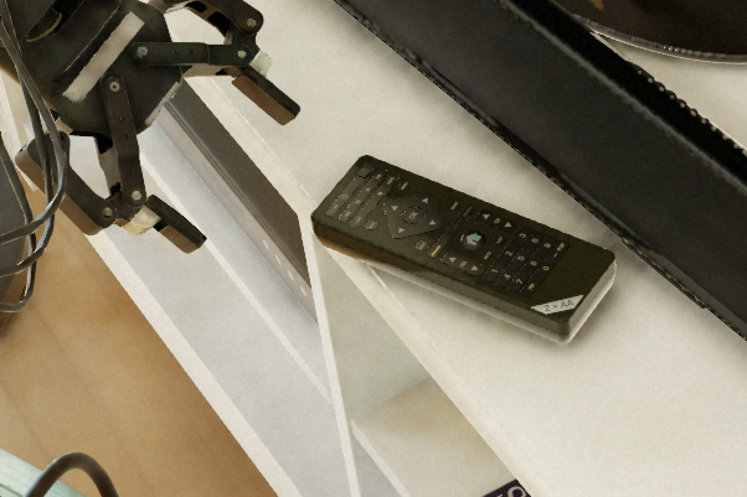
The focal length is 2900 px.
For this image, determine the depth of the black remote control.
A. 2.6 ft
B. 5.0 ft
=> B. 5.0 ft
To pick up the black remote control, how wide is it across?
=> 0.2 ft.
